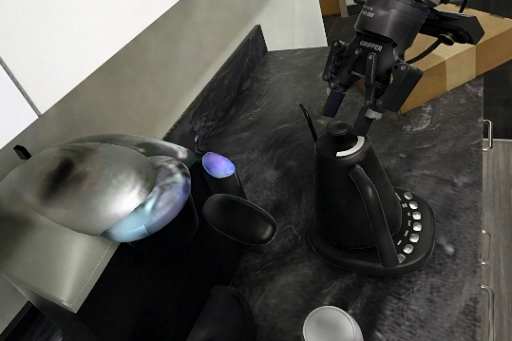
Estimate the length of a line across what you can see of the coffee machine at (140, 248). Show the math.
True span ≈ 33.6 cm
Edge pixels: (17, 166), (210, 295)
Span in the image = √((210 - 17)² + (295 - 166)²) = 232 px
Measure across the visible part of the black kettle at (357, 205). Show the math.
True span ≈ 12.8 cm
Edge pixels: (313, 205), (400, 205)
Span in the image = 400 - 313 = 87 px
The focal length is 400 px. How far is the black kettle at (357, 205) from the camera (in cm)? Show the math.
Depth = focal length · true span / span in the image = 400 · 12.8 / 87 = 58.9 cm
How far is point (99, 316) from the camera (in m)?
0.444
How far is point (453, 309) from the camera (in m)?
0.520
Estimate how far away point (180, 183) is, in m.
0.453
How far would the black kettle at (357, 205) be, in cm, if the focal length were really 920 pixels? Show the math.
Depth = focal length · true span / span in the image = 920 · 12.8 / 87 = 135.4 cm
